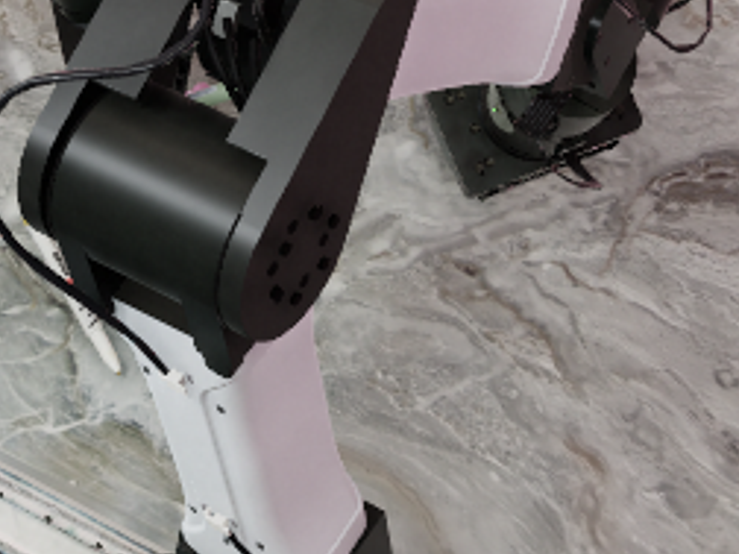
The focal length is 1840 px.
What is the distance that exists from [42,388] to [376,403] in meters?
0.189

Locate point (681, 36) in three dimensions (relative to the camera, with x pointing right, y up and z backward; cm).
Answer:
(19.7, 15.2, -114.4)

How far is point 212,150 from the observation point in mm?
581

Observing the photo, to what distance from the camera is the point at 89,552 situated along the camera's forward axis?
990mm

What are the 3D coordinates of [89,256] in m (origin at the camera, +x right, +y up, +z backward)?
(-0.091, 0.007, -0.609)

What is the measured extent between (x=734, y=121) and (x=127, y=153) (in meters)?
0.599

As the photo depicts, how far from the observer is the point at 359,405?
1019 mm

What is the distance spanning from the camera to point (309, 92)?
0.570 meters

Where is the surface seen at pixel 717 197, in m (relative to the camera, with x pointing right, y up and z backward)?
(0.205, 0.046, -1.072)

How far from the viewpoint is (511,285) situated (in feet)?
3.453

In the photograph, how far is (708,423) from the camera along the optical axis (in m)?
0.989

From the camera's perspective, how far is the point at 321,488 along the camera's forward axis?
2.445 feet

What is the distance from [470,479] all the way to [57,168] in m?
0.446

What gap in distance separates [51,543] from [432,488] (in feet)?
0.669

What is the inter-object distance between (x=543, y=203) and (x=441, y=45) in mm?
423

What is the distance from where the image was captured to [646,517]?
0.962 metres

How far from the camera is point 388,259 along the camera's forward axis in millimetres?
1072
